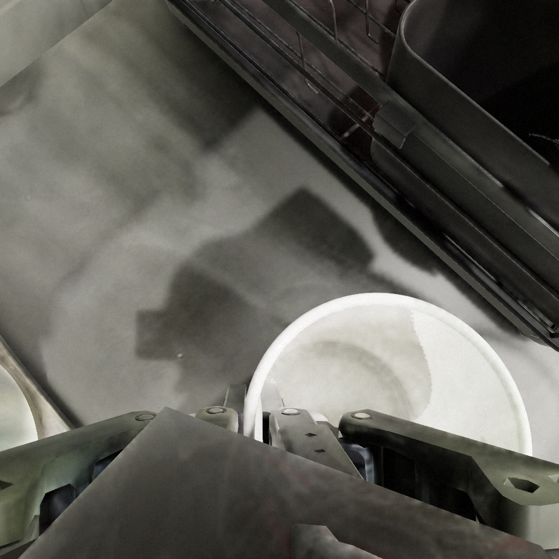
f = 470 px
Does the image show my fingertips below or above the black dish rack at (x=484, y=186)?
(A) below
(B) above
(A) below
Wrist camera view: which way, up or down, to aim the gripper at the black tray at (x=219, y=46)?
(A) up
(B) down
(A) up
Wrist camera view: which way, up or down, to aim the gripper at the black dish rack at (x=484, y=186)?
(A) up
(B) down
(A) up
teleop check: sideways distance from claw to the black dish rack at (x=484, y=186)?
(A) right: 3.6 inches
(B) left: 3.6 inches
(A) right: 3.6 inches
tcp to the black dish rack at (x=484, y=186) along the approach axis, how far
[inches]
0.5 inches
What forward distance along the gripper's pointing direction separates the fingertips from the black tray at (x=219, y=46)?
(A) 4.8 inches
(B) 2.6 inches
(A) 4.8 inches
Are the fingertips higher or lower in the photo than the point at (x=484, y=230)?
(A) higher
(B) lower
(B) lower
